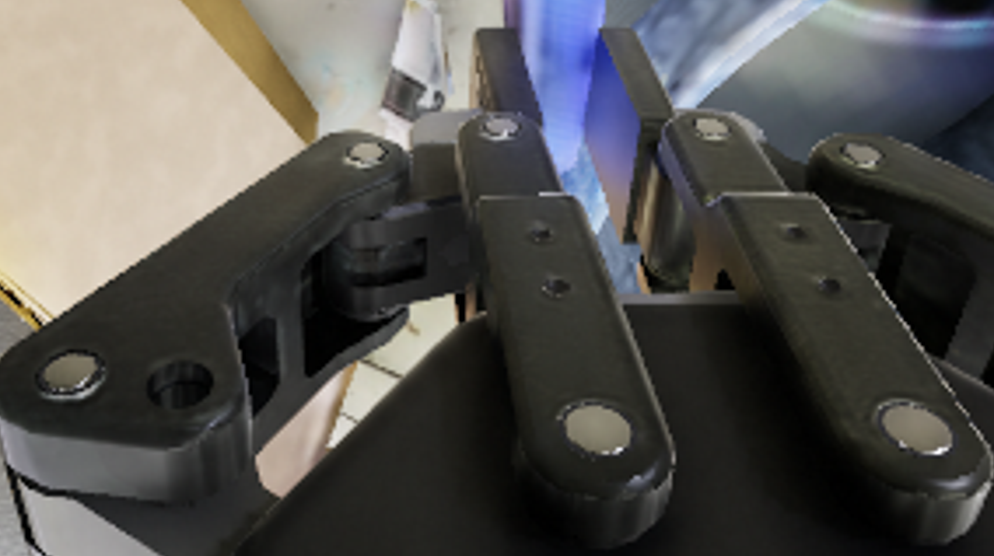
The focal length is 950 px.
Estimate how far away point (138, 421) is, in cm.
8.1
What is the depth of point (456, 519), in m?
0.075
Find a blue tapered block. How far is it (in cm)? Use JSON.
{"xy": [540, 1], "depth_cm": 16.1}
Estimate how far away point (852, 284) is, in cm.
9.1
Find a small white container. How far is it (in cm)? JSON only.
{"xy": [411, 68], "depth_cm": 52.0}
